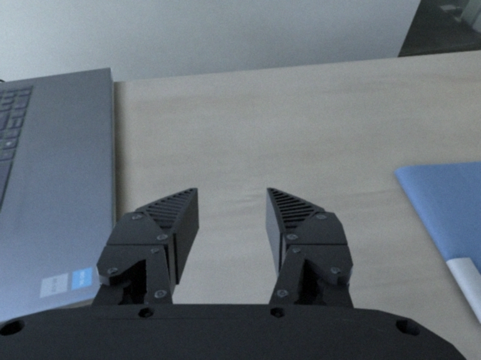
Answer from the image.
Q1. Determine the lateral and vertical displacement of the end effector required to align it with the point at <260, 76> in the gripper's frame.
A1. Approximately 3.7 cm to the right and 10.5 cm up.

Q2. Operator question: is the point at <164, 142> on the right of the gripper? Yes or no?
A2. no

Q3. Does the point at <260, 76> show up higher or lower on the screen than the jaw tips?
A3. The point at <260, 76> is higher in the picture.

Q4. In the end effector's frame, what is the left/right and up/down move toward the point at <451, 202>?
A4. The alignment correction needed for the point at <451, 202> in the tool frame is 22.4 cm to the right and 3.5 cm down.

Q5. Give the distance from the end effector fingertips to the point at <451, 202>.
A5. It's 25.3 cm.

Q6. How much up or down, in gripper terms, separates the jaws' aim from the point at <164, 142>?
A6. Estimate: 1.6 cm up.

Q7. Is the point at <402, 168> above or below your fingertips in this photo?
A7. In the photo, the point at <402, 168> is above the fingertips.

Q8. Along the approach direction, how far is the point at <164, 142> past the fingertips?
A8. Approximately 20.2 cm.

